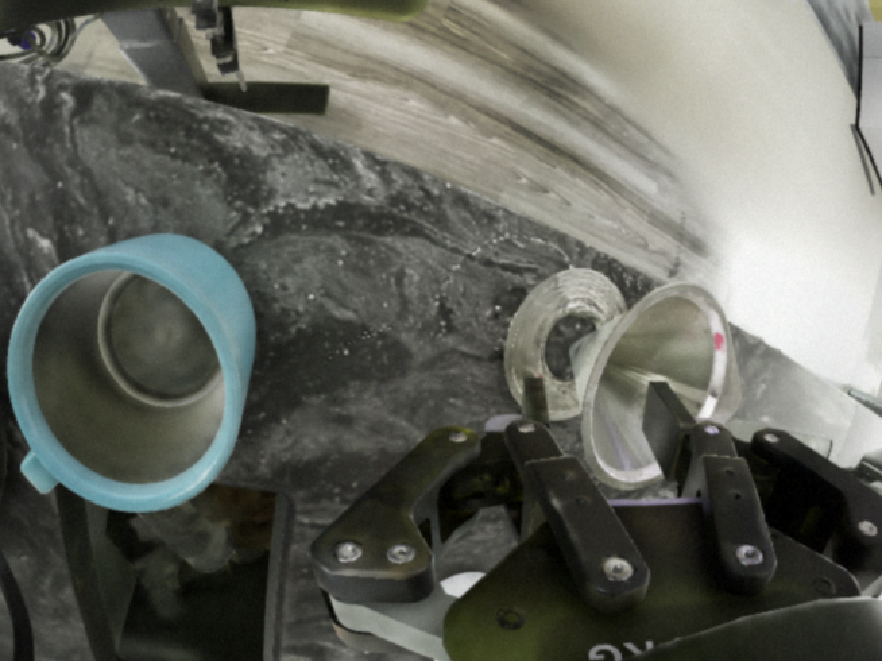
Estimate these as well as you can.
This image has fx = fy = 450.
### whats the distance to point (627, 443) from the gripper fingers
I need it in millimetres. Just the number.
87

### whats the distance to point (271, 163) from the gripper fingers
I need it in millimetres. Just the number.
172

### whats the distance to point (649, 464) from the gripper fingers
I need it in millimetres. Just the number.
91

